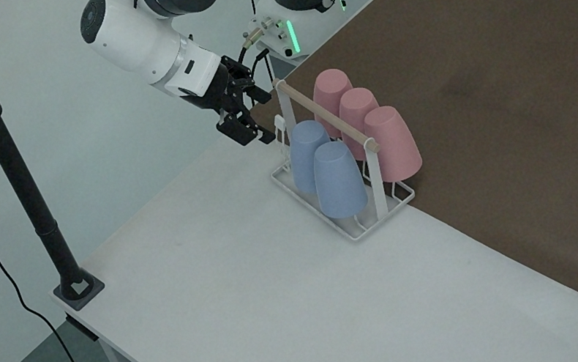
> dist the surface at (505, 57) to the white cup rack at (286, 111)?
Approximately 0.44 m.
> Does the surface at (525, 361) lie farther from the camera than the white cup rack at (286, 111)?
No.
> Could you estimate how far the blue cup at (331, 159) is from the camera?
Approximately 1.79 m.
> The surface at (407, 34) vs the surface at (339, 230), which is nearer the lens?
The surface at (339, 230).
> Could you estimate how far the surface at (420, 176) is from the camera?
Approximately 1.95 m.
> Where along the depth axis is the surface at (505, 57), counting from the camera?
Approximately 2.10 m.
